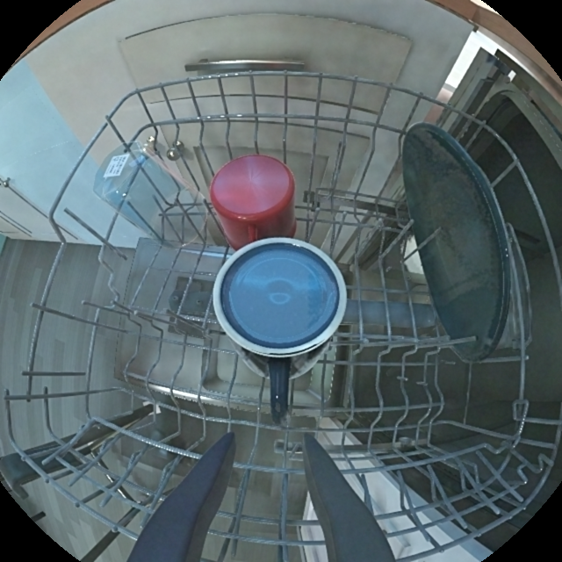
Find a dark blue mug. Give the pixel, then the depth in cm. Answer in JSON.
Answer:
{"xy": [256, 286], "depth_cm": 15.0}

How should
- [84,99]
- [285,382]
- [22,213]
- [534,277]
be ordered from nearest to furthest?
[285,382], [84,99], [534,277], [22,213]

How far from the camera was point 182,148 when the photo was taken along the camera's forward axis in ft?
1.15

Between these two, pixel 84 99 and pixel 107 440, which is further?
pixel 84 99

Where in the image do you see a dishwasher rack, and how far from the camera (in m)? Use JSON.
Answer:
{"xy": [368, 313], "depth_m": 0.246}

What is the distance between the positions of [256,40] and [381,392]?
81.1 cm

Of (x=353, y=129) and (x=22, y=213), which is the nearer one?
(x=353, y=129)

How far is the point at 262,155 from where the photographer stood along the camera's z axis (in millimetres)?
207

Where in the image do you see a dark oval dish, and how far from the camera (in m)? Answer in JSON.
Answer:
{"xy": [470, 217], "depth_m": 0.127}

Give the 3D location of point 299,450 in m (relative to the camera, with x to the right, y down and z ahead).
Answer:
(0.022, 0.209, 0.242)

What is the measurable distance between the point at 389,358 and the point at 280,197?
2.068 feet

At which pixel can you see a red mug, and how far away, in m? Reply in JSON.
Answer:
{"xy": [241, 194], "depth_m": 0.195}

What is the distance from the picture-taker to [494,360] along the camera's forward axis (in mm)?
166

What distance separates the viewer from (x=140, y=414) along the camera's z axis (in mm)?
569

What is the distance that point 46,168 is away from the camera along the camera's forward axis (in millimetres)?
347

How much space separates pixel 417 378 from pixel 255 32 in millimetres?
871

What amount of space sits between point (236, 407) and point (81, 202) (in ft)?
2.49

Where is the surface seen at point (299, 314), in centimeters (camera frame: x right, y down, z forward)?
(1.1, 2.0, 14.0)

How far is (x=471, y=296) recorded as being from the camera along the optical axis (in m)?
0.16

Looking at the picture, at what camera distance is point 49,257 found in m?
0.89

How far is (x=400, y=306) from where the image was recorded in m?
0.25
